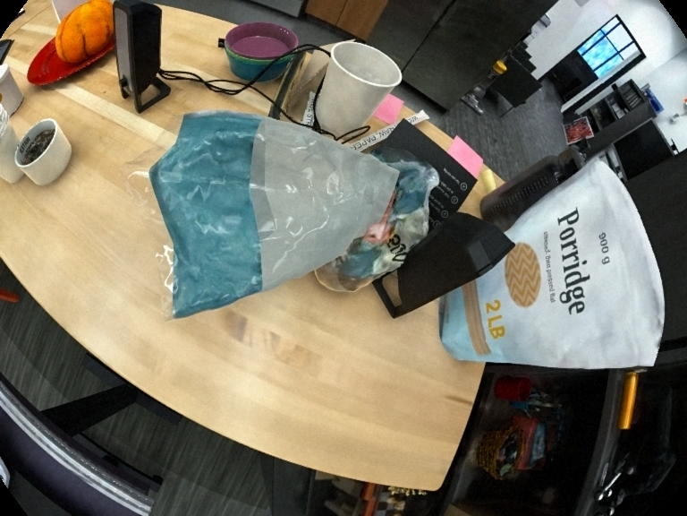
- Along the viewing direction, how far away is pixel (47, 269)? Round it.
- 21 cm
- Estimate the camera's range to the large white cup at pixel (351, 62). Round it.
- 34 cm
- How far from the camera would you say the purple bowl at pixel (271, 38) is? Round it.
- 37 cm
- depth of pixel (288, 446)
Round it.
- 26 cm
